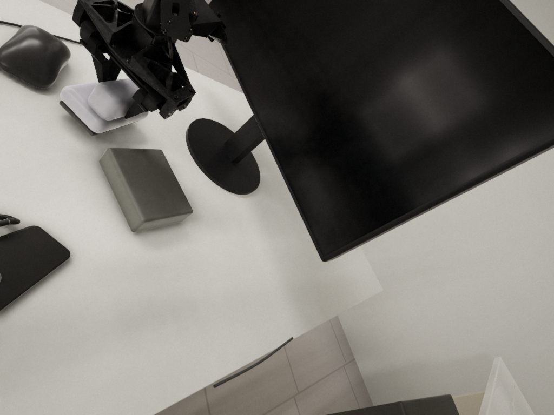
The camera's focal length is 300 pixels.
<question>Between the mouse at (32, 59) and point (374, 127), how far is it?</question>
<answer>roughly 48.0 centimeters</answer>
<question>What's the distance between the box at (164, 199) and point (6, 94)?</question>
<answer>roughly 23.1 centimeters</answer>
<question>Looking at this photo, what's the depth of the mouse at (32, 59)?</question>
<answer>roughly 40.3 centimeters</answer>
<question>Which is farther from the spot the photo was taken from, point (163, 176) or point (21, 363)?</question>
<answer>point (163, 176)</answer>
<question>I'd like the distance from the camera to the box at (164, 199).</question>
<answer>roughly 43.5 centimeters</answer>
